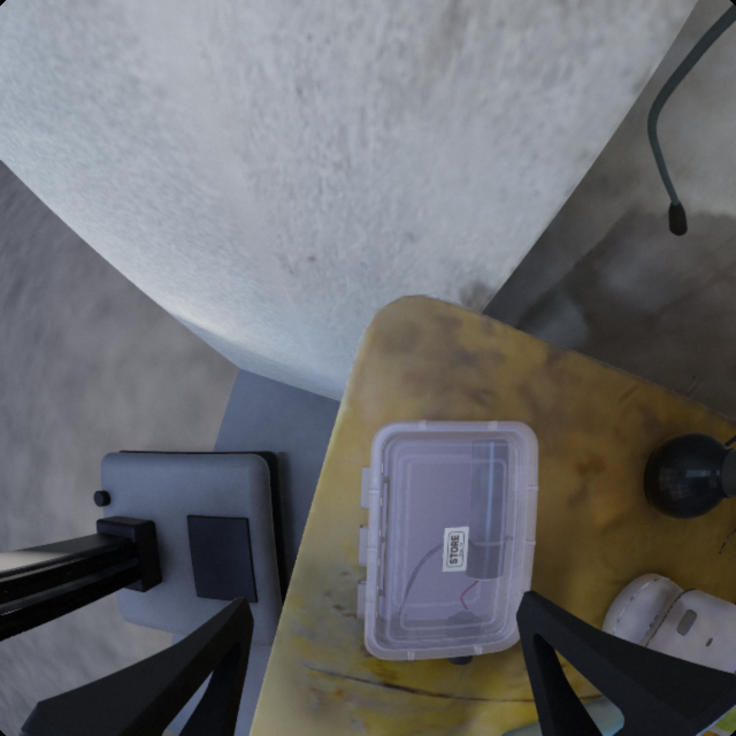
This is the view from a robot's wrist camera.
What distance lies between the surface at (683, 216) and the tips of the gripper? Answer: Around 20.9 centimeters to the surface at (683, 216).
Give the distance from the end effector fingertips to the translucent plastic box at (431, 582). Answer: Roughly 3.6 centimeters.
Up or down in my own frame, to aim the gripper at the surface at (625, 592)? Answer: Move the gripper down.
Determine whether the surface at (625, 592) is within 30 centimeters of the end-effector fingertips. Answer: Yes
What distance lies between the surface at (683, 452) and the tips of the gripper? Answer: Close to 16.6 centimeters.
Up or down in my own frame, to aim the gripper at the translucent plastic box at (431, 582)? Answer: Move down.
